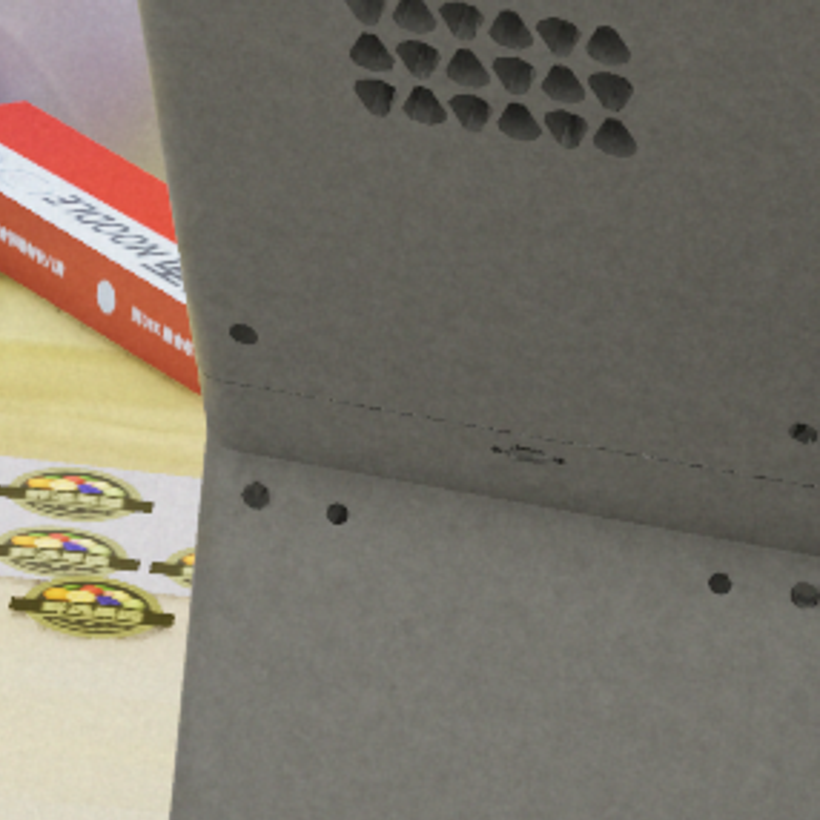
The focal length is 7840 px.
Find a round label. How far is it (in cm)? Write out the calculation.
Location: (107, 612)
Endpoints: (9, 607), (163, 607)
Size in pixels = 163 - 9 = 154 px
Real size ≈ 5.3 cm
Distance = focal length × real size / size in pixels = 7840 × 5.3 / 154 = 269.8 cm
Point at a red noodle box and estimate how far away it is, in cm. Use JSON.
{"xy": [61, 207], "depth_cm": 294.9}
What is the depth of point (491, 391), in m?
2.04
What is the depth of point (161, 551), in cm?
273.7
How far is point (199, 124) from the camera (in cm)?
197.1
